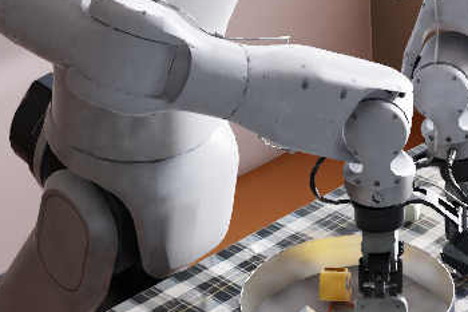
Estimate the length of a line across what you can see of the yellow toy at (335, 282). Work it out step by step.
Physical size ~ 4.2 cm
Edges: (335, 267), (335, 301)
Apparent size = 301 - 267 = 34 px
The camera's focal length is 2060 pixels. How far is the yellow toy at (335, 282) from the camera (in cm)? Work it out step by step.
Distance from the camera = focal length * physical size / apparent size = 2060 * 4.2 / 34 = 254.5 cm
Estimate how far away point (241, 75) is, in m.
2.15
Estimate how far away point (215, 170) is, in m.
2.64
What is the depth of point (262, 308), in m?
2.53
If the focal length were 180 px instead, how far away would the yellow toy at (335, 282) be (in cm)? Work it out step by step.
Distance from the camera = focal length * physical size / apparent size = 180 * 4.2 / 34 = 22.2 cm
